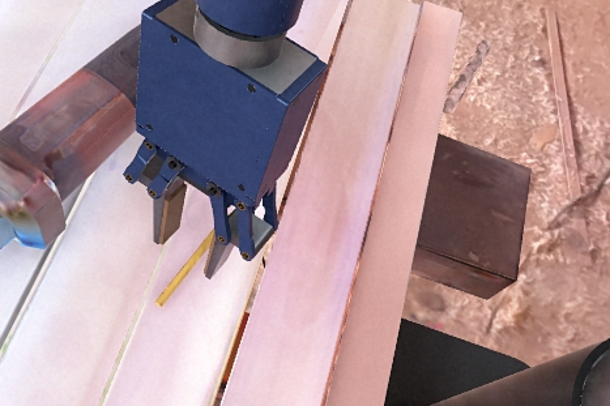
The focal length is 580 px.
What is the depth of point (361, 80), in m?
0.540
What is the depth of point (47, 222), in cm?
38.2
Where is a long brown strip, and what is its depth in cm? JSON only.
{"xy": [566, 127], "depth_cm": 185.8}
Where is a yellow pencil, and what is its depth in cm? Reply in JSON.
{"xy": [196, 257], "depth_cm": 43.4}
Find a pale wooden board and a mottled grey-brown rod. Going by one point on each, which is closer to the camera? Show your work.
Pale wooden board: pixel (267, 363), depth ≈ 42.1 cm
Mottled grey-brown rod: pixel (463, 80), depth ≈ 71.8 cm
Comparison: 42.1 < 71.8
Answer: pale wooden board
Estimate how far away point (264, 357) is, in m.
0.423
